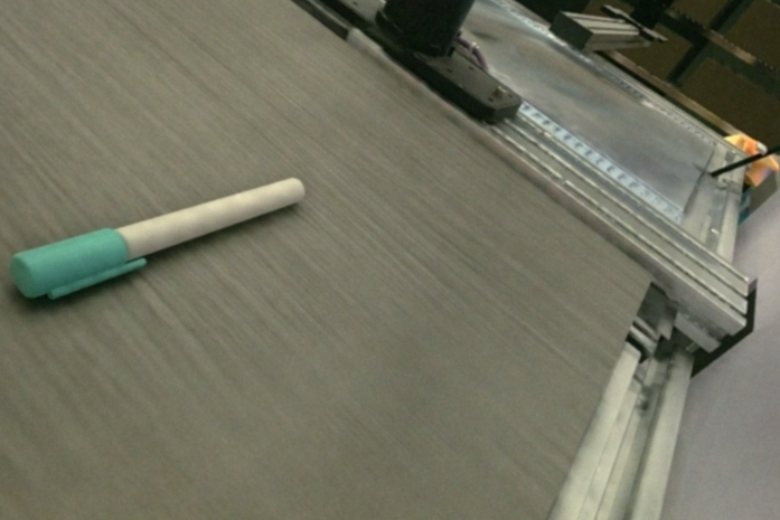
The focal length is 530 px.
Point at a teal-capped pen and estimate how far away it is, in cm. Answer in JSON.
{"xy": [35, 277], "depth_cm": 13.4}
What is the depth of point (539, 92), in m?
0.524
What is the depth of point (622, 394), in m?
0.245
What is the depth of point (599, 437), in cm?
21.7
